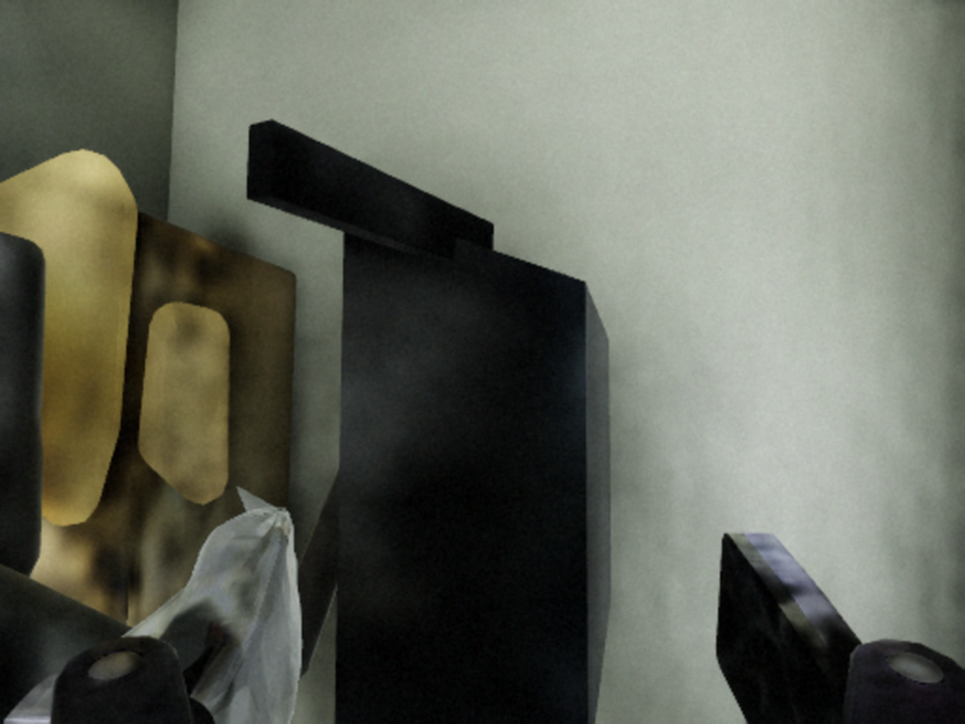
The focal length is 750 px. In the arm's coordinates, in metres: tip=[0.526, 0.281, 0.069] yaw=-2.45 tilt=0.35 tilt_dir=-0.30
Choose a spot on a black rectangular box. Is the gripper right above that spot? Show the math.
Black rectangular box: pixel (445, 347)
Where the gripper would land: (517, 535)
Gap right in the picture: about -0.013 m
Gap up in the picture: about 0.036 m
Picture right, in the arm's axes = (cos(yaw), sin(yaw)) = (cos(-2.45), sin(-2.45)) = (-0.770, -0.638)
Picture up, in the arm's axes = (-sin(yaw), cos(yaw)) = (0.638, -0.770)
Move = gap right * picture right + gap up * picture up = -0.013 * (-0.770, -0.638) + 0.036 * (0.638, -0.770) = (0.033, -0.019) m
Goal = tip + move = (0.526, 0.281) + (0.033, -0.019) = (0.559, 0.262) m
Distance to move = sqrt(0.033^2 + (-0.019)^2) = 0.038 m
Lined up (within 0.02 m)? 0.038 >= 0.02, so no
